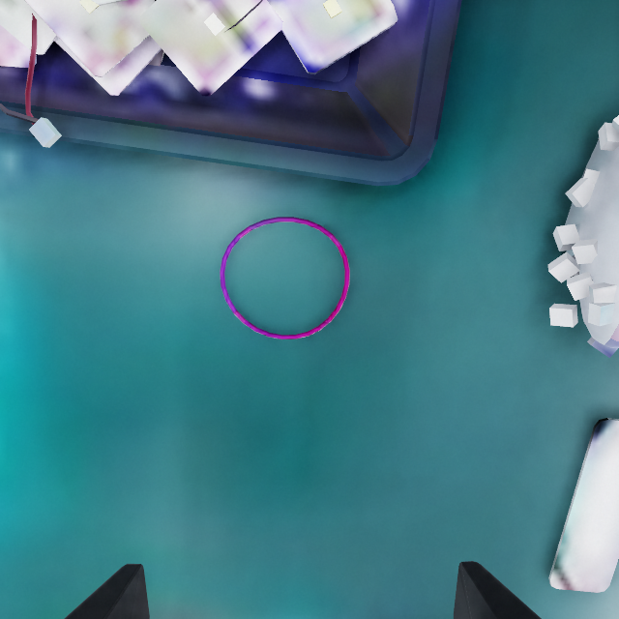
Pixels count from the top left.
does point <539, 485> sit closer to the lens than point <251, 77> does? no
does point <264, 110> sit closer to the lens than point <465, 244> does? yes
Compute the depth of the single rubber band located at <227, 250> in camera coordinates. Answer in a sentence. From the viewpoint of this photo, the single rubber band located at <227, 250> is 0.155 m away.
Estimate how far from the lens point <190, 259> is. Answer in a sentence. Seen from the camera, point <190, 259> lies at a depth of 0.158 m.
